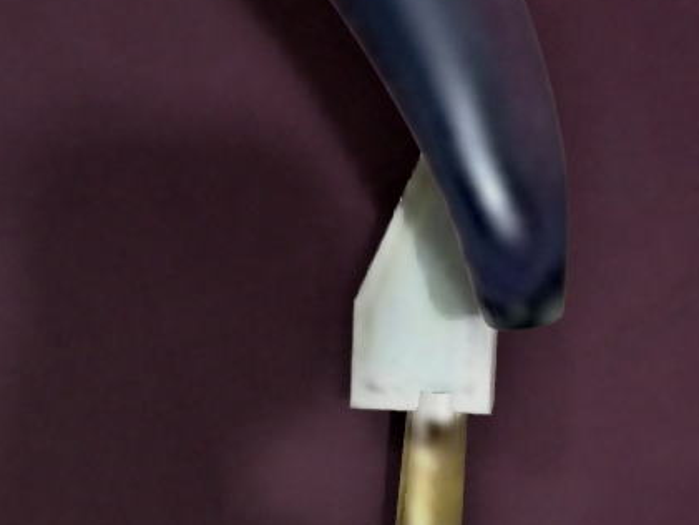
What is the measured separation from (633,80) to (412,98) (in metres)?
0.042

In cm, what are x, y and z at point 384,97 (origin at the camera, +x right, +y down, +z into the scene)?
(0.4, -1.7, 11.3)

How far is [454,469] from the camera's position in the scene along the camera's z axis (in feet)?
0.341

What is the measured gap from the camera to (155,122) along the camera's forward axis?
115 millimetres

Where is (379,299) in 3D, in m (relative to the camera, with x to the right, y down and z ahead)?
(0.003, 0.003, 0.103)

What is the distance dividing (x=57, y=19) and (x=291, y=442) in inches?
1.91

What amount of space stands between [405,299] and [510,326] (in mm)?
23

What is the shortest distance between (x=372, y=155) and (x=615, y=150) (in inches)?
0.97

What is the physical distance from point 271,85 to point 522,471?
4.7cm

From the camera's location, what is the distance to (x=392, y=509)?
117 millimetres

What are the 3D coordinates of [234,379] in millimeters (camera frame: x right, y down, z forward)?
(-12, 12, 117)

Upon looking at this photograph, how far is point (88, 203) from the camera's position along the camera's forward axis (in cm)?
11.6

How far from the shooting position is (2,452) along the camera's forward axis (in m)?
0.120

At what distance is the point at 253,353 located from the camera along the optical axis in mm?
117

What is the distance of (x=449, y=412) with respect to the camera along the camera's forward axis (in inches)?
4.06

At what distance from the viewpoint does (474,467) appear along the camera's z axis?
116 millimetres

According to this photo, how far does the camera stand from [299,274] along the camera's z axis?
115 millimetres
